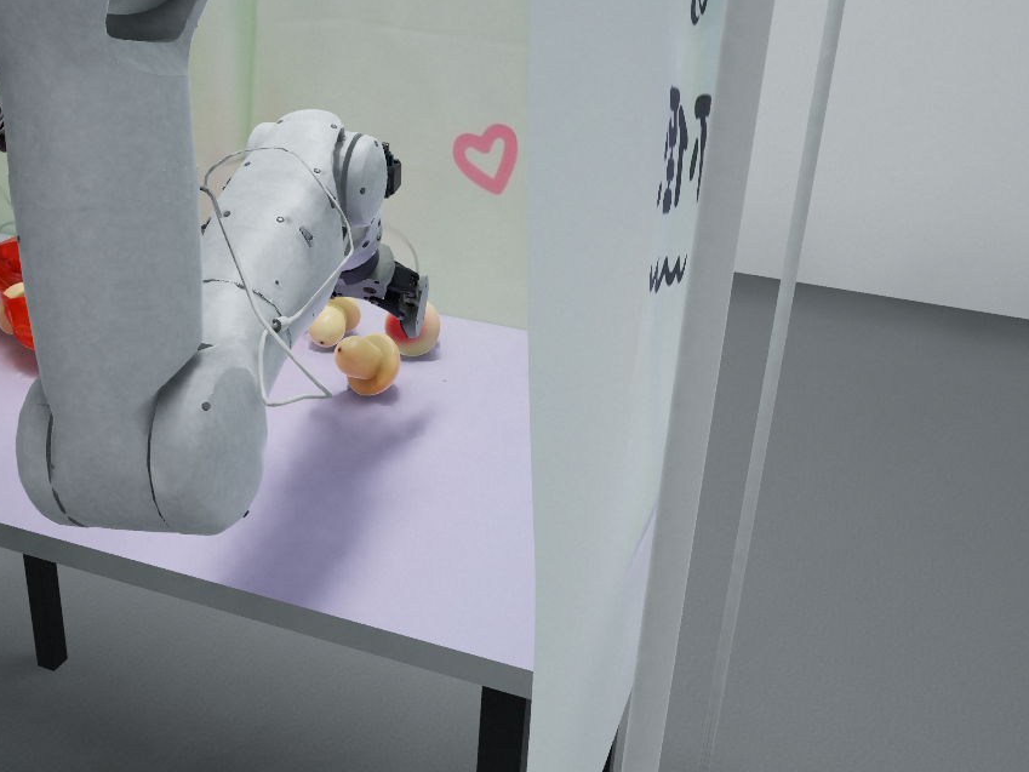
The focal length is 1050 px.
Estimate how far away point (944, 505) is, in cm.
235.1
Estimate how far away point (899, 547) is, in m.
2.19
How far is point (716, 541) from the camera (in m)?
2.19
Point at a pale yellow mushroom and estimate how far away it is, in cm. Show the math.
Position in the image: (376, 356)
Edge pixels: (338, 368), (399, 360)
Size in pixels = sqrt((399 - 338)^2 + (368 - 360)^2) = 62 px
Actual size ≈ 6.4 cm
Distance = focal length * actual size / size in pixels = 1050 * 6.4 / 62 = 108.4 cm
